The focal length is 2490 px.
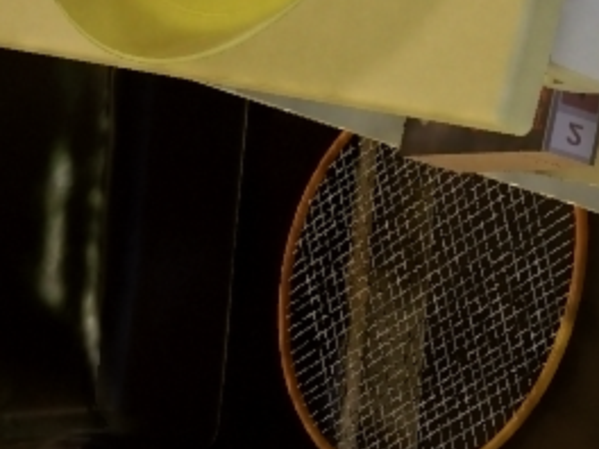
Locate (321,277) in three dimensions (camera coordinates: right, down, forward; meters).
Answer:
(0.018, 0.045, 2.132)

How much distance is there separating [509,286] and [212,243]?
449 mm

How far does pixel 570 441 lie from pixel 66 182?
23.58 inches

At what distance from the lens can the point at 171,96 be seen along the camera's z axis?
6.641 feet

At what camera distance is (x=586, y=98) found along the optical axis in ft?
3.426

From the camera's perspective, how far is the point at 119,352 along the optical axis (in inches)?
77.85

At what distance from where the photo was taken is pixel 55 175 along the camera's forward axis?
2046mm

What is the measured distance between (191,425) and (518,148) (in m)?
1.001

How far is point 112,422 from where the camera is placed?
6.481 feet

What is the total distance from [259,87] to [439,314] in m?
0.981

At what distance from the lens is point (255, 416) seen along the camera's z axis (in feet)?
6.783

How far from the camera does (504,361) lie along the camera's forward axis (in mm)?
1644

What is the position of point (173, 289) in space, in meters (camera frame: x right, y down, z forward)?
(-0.101, 0.052, 2.009)

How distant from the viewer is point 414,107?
67.5cm

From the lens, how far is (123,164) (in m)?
2.006

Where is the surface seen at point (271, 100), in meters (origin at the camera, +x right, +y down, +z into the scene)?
(-0.013, -0.055, 1.116)
